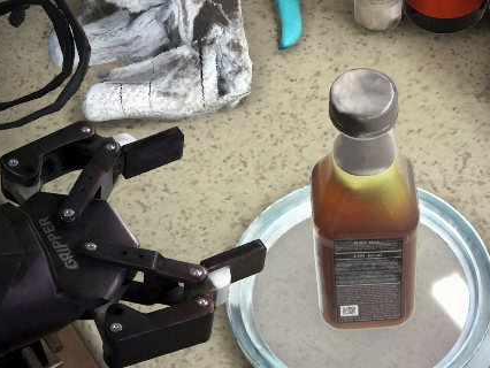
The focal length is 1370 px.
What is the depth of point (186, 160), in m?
1.05
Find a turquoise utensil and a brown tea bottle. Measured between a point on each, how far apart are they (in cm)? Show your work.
Turquoise utensil: at (291, 14), depth ≈ 111.3 cm
Brown tea bottle: at (372, 212), depth ≈ 83.9 cm
Difference across the image ≈ 16.2 cm
Depth difference = 111.3 - 83.9 = 27.4 cm
Total distance = sqrt(difference across the image^2 + depth difference^2) = sqrt(16.2^2 + 27.4^2) = 31.8 cm
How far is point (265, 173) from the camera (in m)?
1.03
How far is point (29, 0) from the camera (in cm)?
68.6
